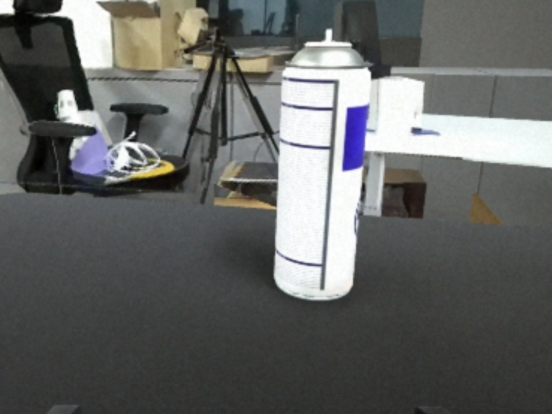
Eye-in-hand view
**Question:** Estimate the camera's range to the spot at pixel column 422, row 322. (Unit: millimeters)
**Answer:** Around 380 millimeters.

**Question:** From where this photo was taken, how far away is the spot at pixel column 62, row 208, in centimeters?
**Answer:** Around 56.6 centimeters.

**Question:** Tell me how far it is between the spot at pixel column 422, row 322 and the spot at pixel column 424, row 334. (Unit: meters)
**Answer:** Around 0.016 meters.

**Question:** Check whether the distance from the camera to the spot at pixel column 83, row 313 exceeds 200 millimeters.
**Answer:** Yep.

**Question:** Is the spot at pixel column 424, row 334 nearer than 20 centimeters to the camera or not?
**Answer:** Nope.

